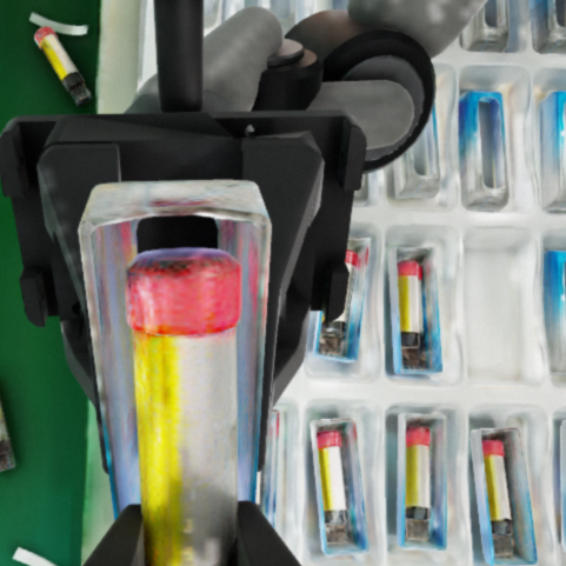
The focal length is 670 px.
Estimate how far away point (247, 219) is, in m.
0.091
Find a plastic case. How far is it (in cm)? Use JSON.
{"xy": [561, 361], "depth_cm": 41.3}
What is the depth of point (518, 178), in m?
0.448
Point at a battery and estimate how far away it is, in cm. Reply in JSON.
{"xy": [191, 535], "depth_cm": 10.0}
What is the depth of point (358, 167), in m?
0.188
